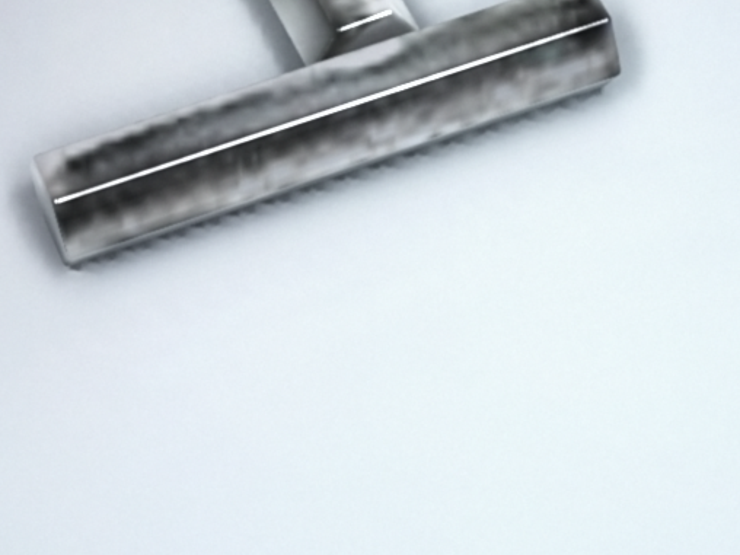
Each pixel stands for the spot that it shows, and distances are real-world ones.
Operator: distance pixel (525, 360) and pixel (257, 149)
Robot: ~34 mm
Operator: Find the distance between pixel (294, 497) and the camera.
Robot: ~279 mm
Operator: Please determine how far apart pixel (273, 232) and pixel (648, 436) are.
Robot: ~44 mm
